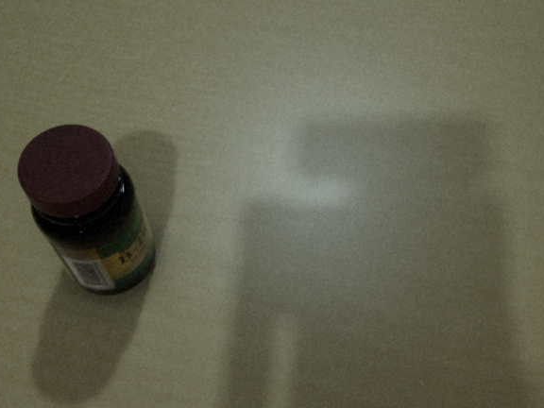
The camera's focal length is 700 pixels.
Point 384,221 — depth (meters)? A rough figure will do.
about 0.39 m
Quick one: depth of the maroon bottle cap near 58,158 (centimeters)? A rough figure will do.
about 29 cm
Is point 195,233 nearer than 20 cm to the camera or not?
no
